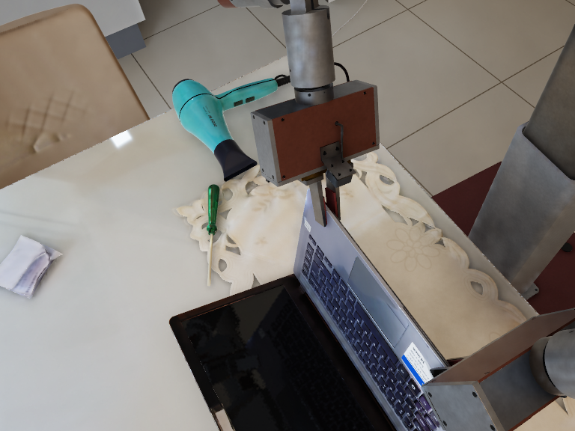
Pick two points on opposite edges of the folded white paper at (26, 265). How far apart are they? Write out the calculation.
Actual size ≈ 9.8 cm
Edges: (9, 290), (42, 244)
Size in pixels = √((42 − 9)² + (290 − 244)²) = 57 px
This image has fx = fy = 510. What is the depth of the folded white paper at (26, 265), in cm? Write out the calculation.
Distance from the camera = focal length × actual size ÷ size in pixels = 510 × 9.8 ÷ 57 = 87.7 cm
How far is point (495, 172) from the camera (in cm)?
150.6
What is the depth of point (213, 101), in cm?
102.0
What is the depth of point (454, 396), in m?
0.42
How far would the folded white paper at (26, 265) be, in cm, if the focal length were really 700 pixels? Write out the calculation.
Distance from the camera = focal length × actual size ÷ size in pixels = 700 × 9.8 ÷ 57 = 120.4 cm
